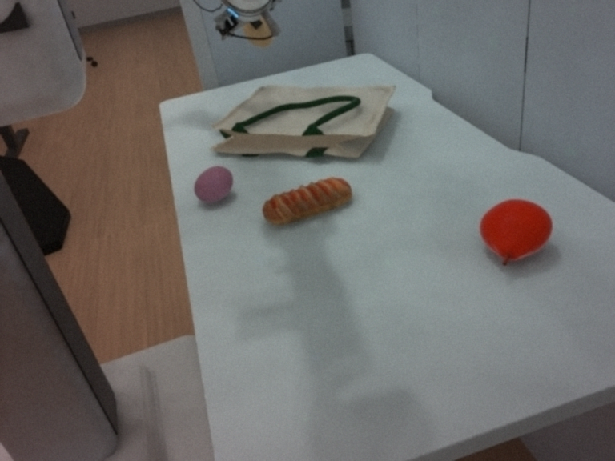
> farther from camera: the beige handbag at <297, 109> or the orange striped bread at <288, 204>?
The beige handbag.
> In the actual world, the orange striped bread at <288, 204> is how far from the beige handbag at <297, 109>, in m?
0.329 m.
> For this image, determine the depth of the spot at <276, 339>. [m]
0.639 m.
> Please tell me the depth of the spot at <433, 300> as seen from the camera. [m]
0.654 m.
